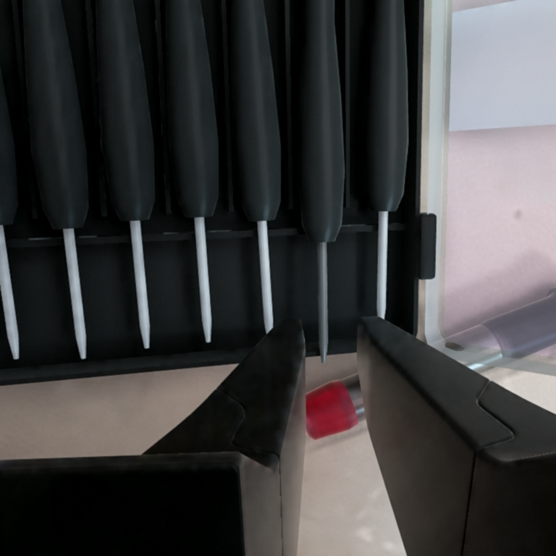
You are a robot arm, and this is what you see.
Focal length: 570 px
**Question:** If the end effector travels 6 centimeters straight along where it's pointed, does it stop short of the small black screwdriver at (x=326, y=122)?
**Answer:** no

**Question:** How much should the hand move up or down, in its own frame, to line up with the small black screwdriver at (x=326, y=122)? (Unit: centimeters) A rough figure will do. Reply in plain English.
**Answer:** In gripper coordinates, the vertical correction needed to align with the small black screwdriver at (x=326, y=122) is 4 centimeters up.

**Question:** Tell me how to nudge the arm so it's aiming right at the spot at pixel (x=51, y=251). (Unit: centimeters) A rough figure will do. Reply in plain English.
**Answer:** You'd go 6 centimeters to the left and 1 centimeter up.

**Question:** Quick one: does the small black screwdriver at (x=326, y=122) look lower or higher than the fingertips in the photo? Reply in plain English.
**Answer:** The small black screwdriver at (x=326, y=122) is higher in the photo.

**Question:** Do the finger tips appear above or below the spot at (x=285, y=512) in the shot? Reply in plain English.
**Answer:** In the shot, the finger tips are above the spot at (x=285, y=512).

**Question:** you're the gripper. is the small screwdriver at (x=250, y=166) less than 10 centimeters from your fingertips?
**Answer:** yes

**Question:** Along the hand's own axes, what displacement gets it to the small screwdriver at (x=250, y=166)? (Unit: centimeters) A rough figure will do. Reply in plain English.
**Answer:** The fingertips will meet the small screwdriver at (x=250, y=166) after a gripper-frame move of 2 centimeters to the left, 3 centimeters up and 3 centimeters forward.

